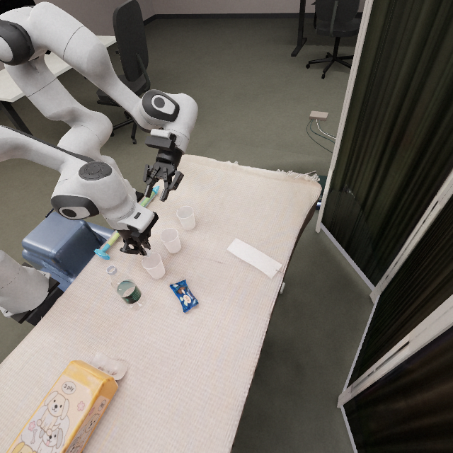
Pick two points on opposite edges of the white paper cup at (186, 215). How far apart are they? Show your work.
True span ≈ 9.7 cm
Opposite edges: (181, 206), (193, 227)
Apparent span = √((193 - 181)² + (227 - 206)²) = 24 px
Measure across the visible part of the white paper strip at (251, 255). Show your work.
True span ≈ 20.3 cm
Opposite edges: (232, 242), (276, 271)
Apparent span = √((276 - 232)² + (271 - 242)²) = 53 px
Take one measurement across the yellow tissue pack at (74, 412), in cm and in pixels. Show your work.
True span ≈ 14.9 cm
Opposite edges: (47, 394), (95, 427)
Apparent span = √((95 - 47)² + (427 - 394)²) = 58 px
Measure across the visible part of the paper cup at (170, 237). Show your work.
True span ≈ 9.5 cm
Opposite edges: (166, 229), (177, 251)
Apparent span = √((177 - 166)² + (251 - 229)²) = 25 px
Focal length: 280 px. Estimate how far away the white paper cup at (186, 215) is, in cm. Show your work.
Distance from the camera = focal length · true span / apparent span = 280 · 9.7 / 24 = 113.2 cm
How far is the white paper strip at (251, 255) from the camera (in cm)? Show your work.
Distance from the camera = focal length · true span / apparent span = 280 · 20.3 / 53 = 107.2 cm
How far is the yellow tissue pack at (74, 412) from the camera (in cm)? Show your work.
Distance from the camera = focal length · true span / apparent span = 280 · 14.9 / 58 = 71.9 cm
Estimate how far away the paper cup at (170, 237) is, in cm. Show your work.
Distance from the camera = focal length · true span / apparent span = 280 · 9.5 / 25 = 106.4 cm
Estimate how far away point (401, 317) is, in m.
0.848
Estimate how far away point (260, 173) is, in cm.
131.3
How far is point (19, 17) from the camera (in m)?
0.728
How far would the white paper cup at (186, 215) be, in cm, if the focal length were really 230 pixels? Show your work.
Distance from the camera = focal length · true span / apparent span = 230 · 9.7 / 24 = 93.0 cm
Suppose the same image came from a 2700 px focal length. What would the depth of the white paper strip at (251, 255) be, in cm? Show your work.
Distance from the camera = focal length · true span / apparent span = 2700 · 20.3 / 53 = 1034.2 cm
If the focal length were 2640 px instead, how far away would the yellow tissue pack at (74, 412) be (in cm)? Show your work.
Distance from the camera = focal length · true span / apparent span = 2640 · 14.9 / 58 = 678.2 cm
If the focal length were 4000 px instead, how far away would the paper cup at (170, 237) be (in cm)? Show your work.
Distance from the camera = focal length · true span / apparent span = 4000 · 9.5 / 25 = 1520.0 cm
